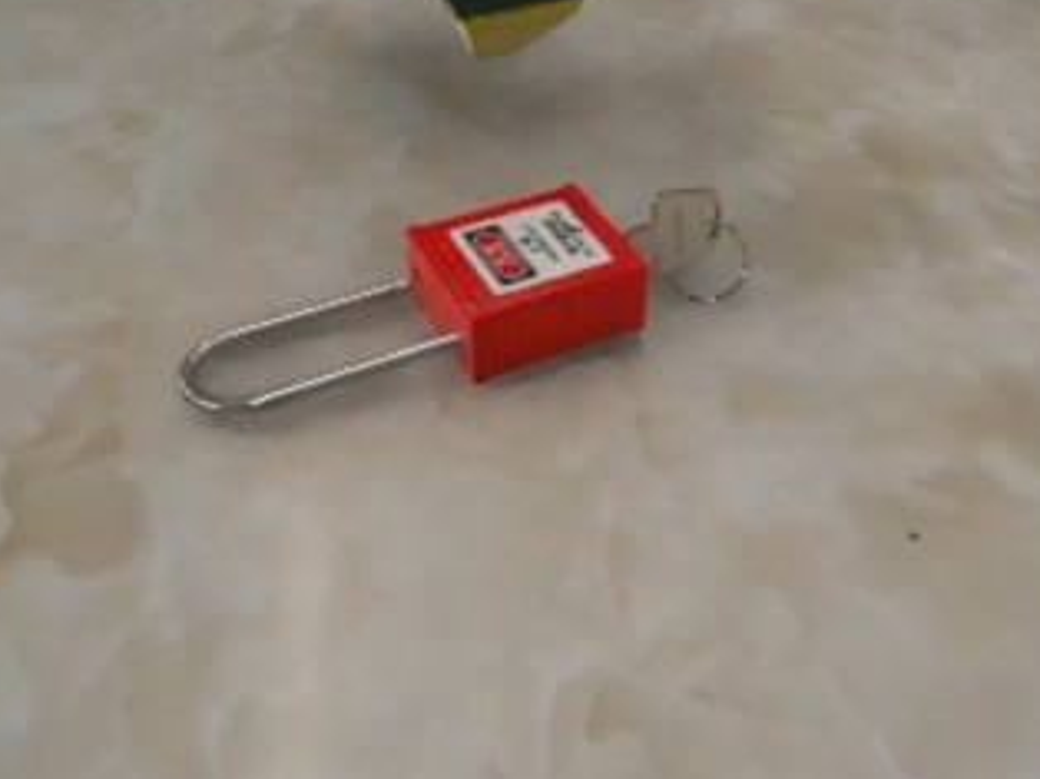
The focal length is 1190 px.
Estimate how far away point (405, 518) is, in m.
0.237
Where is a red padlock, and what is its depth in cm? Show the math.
Pixel: (574, 286)
Edges: (176, 378), (638, 253)
Size in pixels = √((638 - 176)² + (378 - 253)²) = 479 px
Real size ≈ 10.5 cm
Distance from the camera = focal length · real size / size in pixels = 1190 · 10.5 / 479 = 26.1 cm
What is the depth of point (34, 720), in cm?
19.1
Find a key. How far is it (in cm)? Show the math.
Pixel: (667, 243)
Edges: (663, 274), (721, 215)
Size in pixels = √((721 - 663)² + (274 - 215)²) = 83 px
Real size ≈ 2.1 cm
Distance from the camera = focal length · real size / size in pixels = 1190 · 2.1 / 83 = 30.1 cm
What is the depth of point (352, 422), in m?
0.256
